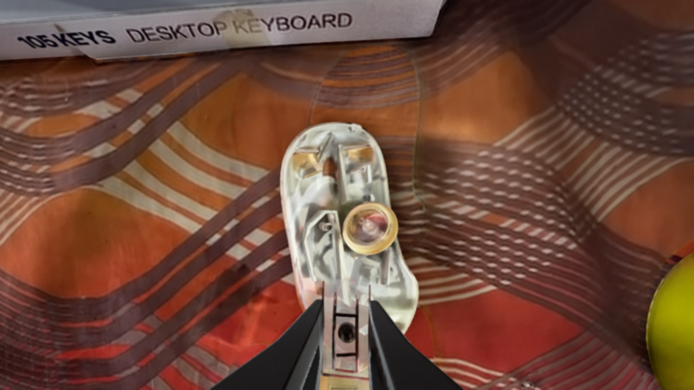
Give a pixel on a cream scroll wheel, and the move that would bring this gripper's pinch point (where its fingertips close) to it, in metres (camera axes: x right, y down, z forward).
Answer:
[369, 227], offset (0.010, -0.028, 0.027)

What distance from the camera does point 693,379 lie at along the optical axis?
5.27 inches

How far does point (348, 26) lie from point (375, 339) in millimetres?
133

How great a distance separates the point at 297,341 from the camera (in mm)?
73

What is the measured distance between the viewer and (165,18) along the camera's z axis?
0.450 ft

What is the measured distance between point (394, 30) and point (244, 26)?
7.0 centimetres

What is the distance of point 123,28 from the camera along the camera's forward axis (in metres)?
0.141

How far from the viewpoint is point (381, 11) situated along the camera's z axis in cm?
13.7

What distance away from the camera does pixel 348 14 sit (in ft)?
0.452

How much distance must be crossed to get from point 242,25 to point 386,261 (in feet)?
0.420

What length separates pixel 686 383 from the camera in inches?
5.41

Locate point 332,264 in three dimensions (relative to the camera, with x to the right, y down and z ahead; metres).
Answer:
(-0.007, 0.034, 0.149)

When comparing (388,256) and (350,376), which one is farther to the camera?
(388,256)

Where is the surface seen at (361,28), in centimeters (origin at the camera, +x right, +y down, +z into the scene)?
(0.7, -7.8, 14.5)

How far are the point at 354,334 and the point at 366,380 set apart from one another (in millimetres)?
17

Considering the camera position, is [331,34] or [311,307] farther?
[331,34]

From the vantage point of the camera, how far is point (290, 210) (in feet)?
0.442
